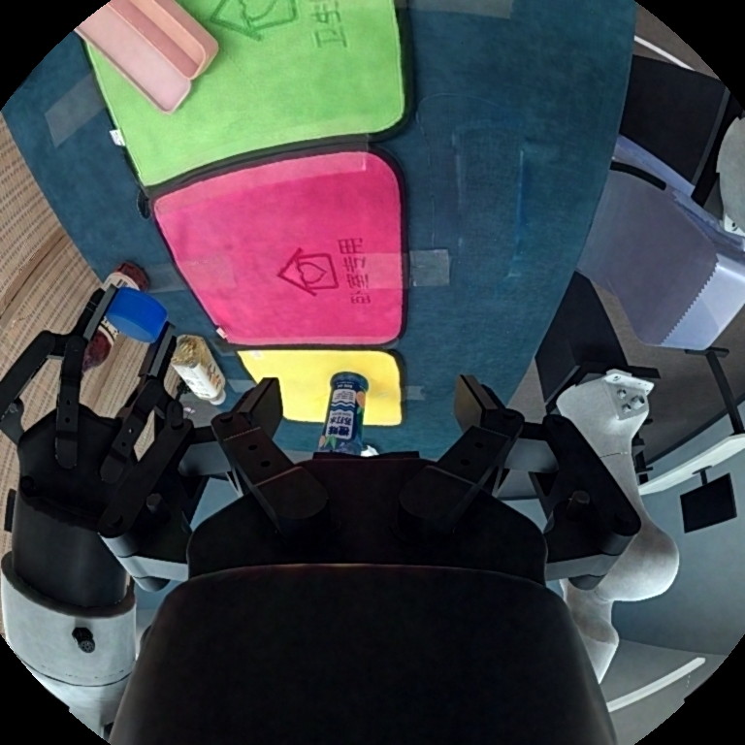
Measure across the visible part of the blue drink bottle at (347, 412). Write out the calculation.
Physical size ≈ 6.1 cm
Endpoints: (327, 410), (363, 414)
Size in pixels = √((363 − 327)² + (414 − 410)²) = 36 px
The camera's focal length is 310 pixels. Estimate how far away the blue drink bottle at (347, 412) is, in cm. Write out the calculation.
Depth = focal length × physical size / size in pixels = 310 × 6.1 / 36 = 52.5 cm
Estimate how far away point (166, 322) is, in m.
0.170
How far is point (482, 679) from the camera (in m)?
0.016
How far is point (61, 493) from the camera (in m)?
0.095
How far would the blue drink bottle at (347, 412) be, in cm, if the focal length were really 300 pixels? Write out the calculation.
Depth = focal length × physical size / size in pixels = 300 × 6.1 / 36 = 50.8 cm
